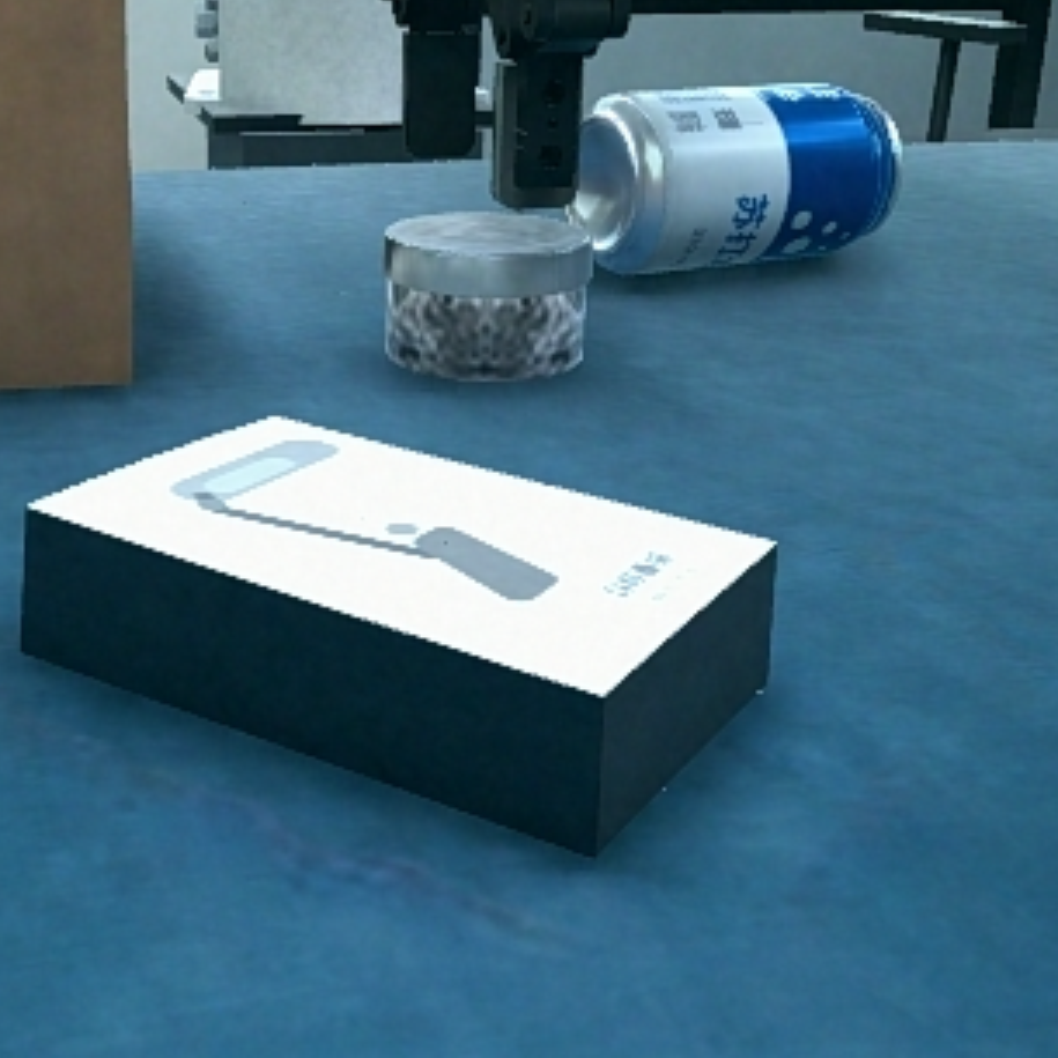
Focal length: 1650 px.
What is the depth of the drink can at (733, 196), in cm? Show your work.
Real span: about 6.2 cm
Edges: (729, 87), (737, 263)
Apparent span = sqrt((737 - 729)^2 + (263 - 87)^2) = 176 px
Depth = focal length * real span / apparent span = 1650 * 6.2 / 176 = 58.1 cm
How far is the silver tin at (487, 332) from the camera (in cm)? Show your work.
Real span: about 5.7 cm
Edges: (385, 330), (582, 334)
Apparent span = sqrt((582 - 385)^2 + (334 - 330)^2) = 197 px
Depth = focal length * real span / apparent span = 1650 * 5.7 / 197 = 47.7 cm
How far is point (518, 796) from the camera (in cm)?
24.3
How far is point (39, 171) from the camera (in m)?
0.432
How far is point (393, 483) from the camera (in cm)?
30.4
